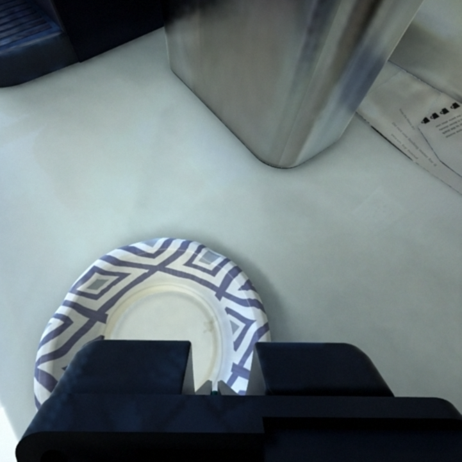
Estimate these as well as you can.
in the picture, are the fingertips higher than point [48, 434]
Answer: Yes.
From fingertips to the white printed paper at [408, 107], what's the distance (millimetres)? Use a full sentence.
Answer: The gap from the gripper tips to the white printed paper at [408, 107] is around 382 millimetres.
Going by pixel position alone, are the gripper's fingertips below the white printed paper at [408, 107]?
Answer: Yes.
